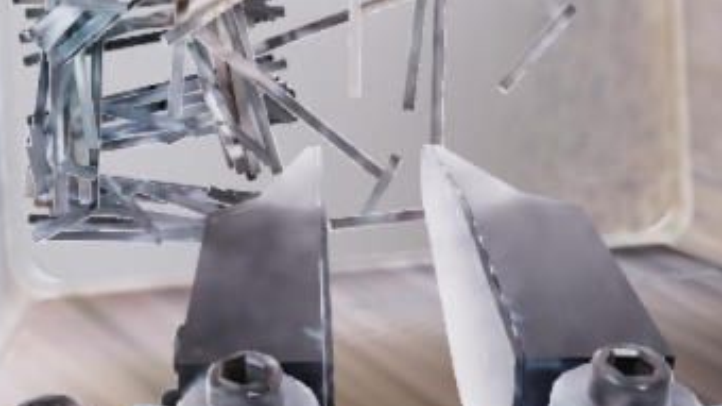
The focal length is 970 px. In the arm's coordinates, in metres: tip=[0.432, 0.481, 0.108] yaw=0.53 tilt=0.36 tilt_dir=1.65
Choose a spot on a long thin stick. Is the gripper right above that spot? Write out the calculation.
Long thin stick: pixel (177, 32)
Going straight down, the gripper lands at: (278, 130)
Error right in the image ≈ -0.023 m
Error up in the image ≈ 0.022 m
Image right, in the arm's axes = (cos(yaw), sin(yaw)) = (cos(0.53), sin(0.53)) = (0.863, 0.506)
Image up, in the arm's axes = (-sin(yaw), cos(yaw)) = (-0.506, 0.863)
Move = error right × image right + error up × image up = -0.023 × (0.863, 0.506) + 0.022 × (-0.506, 0.863) = (-0.031, 0.007) m
Target = tip + move = (0.432, 0.481) + (-0.031, 0.007) = (0.401, 0.488) m
Distance to move = √((-0.031)² + 0.007²) = 0.032 m
Lined up (within 0.02 m)? 0.032 ≥ 0.02, so no
